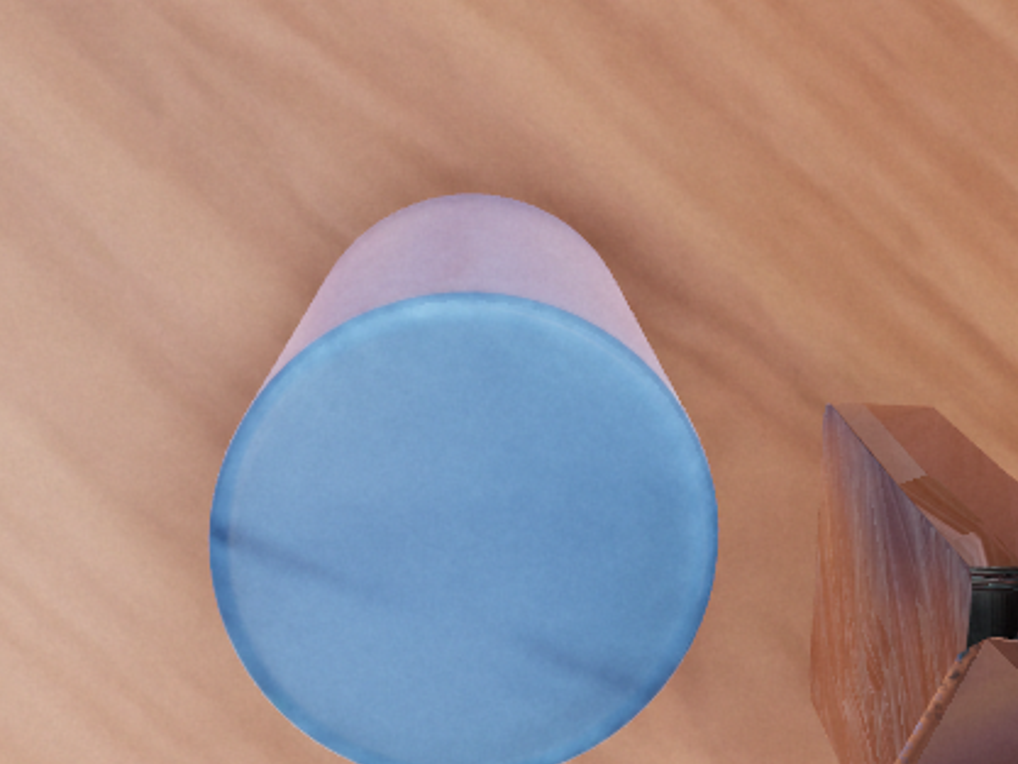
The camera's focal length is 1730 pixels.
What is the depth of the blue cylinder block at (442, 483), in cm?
10.0
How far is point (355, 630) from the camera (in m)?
0.101
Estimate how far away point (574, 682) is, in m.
0.101
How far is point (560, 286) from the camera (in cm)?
10.7
